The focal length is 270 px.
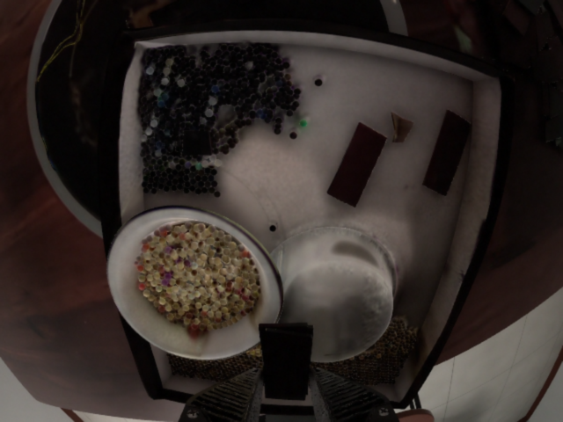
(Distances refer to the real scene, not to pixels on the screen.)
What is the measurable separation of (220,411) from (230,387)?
19 mm

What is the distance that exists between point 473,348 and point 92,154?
1859 mm

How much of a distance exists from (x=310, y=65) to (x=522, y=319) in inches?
78.35

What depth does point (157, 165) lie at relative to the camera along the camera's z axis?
0.17 metres

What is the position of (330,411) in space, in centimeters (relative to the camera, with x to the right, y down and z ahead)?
(1.9, 7.8, 8.5)

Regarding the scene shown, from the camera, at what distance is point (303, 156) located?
0.17 meters

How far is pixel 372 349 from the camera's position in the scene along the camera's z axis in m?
0.21

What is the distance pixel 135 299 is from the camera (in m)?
0.16

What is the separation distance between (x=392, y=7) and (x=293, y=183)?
0.15m

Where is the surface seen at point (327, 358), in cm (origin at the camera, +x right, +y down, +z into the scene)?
(3.2, 10.2, 16.7)

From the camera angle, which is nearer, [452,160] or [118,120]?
[118,120]

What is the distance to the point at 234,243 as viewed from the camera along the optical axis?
0.16 m

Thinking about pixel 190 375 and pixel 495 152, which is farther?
pixel 190 375

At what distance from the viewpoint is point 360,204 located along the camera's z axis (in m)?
0.18

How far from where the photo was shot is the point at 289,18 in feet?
0.36

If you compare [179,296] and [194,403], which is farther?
[179,296]

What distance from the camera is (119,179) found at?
0.15 meters
